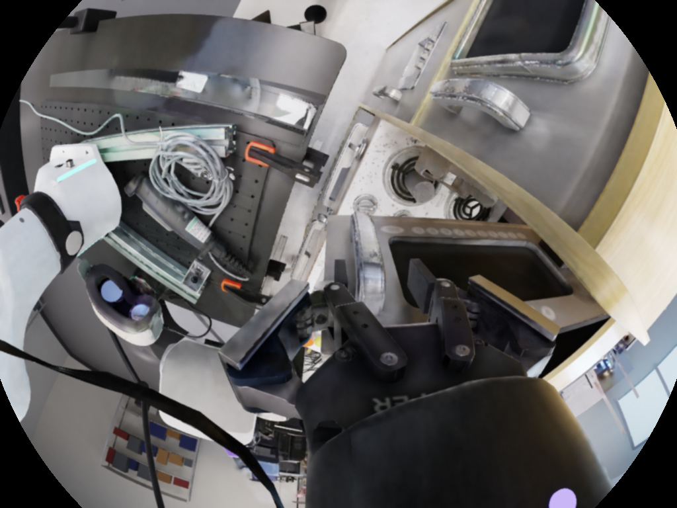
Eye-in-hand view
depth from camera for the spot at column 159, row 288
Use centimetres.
It's 42.1 centimetres away.

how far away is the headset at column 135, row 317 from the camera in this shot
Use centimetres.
Its depth is about 35.1 centimetres.

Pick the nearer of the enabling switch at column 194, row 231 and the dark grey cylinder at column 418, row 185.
Should be the enabling switch.

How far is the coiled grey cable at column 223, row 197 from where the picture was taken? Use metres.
Approximately 0.315 metres.

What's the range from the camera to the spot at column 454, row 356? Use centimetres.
The spot at column 454, row 356 sits about 6.9 centimetres away.

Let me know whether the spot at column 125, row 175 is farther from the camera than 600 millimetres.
no

